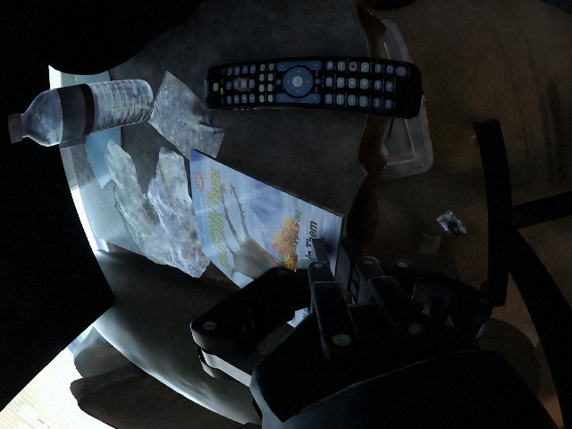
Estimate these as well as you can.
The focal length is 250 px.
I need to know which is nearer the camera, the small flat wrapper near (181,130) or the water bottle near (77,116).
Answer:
The closer one is the water bottle.
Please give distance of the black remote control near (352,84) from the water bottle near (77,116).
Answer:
Estimated: 272 mm.
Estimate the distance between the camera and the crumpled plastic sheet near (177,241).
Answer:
The crumpled plastic sheet near (177,241) sits about 347 mm away.
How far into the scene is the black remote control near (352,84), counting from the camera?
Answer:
I'd estimate 173 mm.
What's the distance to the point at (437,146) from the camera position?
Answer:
Maybe 648 mm.
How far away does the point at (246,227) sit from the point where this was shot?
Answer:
The camera is 232 mm from the point at (246,227).
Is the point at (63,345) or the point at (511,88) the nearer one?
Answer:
The point at (63,345).
